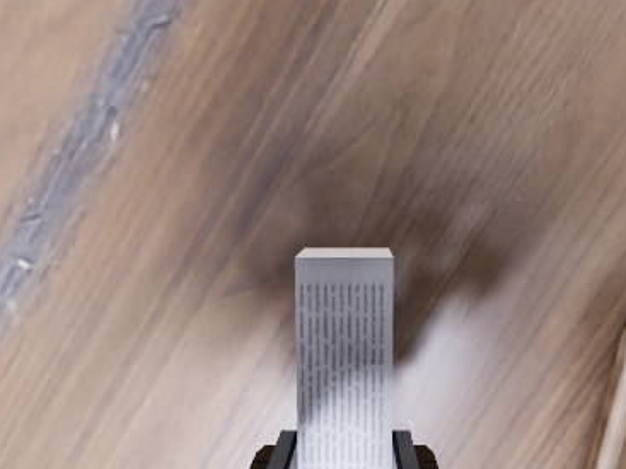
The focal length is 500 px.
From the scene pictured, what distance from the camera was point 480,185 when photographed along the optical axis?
0.660 ft

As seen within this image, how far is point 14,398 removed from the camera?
229 millimetres

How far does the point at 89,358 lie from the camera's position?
22.4cm

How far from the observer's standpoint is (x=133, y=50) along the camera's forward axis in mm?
210

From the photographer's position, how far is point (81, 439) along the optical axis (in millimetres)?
228

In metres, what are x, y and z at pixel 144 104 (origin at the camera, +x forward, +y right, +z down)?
(0.211, -0.067, -0.052)

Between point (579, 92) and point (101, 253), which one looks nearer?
point (579, 92)

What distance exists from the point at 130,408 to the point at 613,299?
0.21 m

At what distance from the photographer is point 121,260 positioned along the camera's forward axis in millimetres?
218

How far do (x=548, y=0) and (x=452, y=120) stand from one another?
5.9 cm

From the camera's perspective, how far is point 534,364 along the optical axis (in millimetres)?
206

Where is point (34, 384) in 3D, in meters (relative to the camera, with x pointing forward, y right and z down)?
(0.227, -0.119, 0.065)

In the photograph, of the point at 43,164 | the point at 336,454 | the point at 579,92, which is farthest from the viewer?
the point at 43,164

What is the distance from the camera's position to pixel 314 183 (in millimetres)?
208

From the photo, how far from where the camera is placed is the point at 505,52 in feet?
0.64

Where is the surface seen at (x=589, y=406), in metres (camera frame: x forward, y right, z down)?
(0.205, 0.121, 0.075)

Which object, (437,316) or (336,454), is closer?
(336,454)

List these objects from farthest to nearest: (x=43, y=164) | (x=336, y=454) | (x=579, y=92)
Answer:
(x=43, y=164) > (x=579, y=92) > (x=336, y=454)

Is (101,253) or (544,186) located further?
(101,253)

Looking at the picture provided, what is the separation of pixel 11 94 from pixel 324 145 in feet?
0.42

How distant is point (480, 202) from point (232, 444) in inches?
5.89

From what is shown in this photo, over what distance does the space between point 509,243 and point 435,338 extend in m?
0.05

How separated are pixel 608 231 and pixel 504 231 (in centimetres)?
4.4
